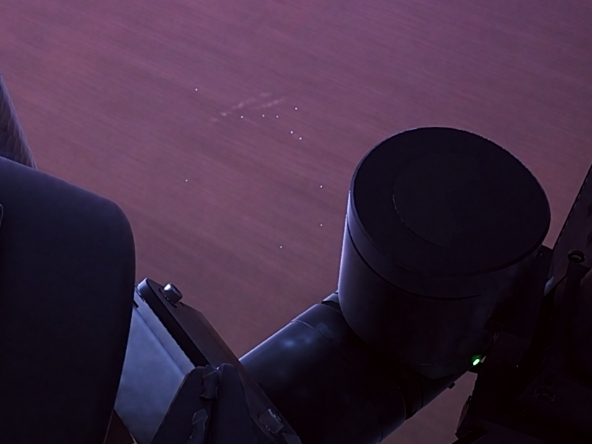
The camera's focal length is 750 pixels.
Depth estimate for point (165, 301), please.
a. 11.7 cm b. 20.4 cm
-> b
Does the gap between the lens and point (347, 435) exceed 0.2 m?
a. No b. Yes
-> b
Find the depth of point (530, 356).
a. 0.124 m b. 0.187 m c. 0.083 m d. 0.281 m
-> d
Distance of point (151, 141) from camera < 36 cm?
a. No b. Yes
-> a
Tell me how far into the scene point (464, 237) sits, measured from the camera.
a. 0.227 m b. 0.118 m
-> a
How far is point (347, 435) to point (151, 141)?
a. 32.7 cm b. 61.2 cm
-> a
